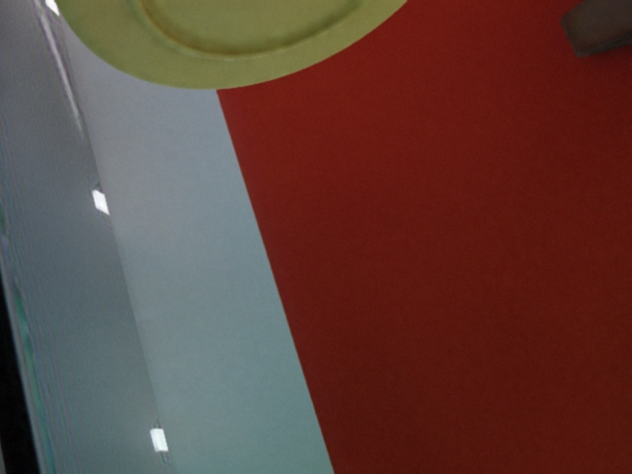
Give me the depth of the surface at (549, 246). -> 55.3 centimeters.
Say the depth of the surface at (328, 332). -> About 57.9 centimeters.
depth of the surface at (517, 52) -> Close to 59.2 centimeters.
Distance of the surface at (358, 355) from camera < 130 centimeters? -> yes
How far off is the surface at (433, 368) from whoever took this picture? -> The surface at (433, 368) sits about 55.4 centimeters away.
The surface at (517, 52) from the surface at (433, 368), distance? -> Best guess: 23.6 centimeters.
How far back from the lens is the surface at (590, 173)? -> It's 55.8 centimeters away.
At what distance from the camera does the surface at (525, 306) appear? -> It's about 54.8 centimeters away.
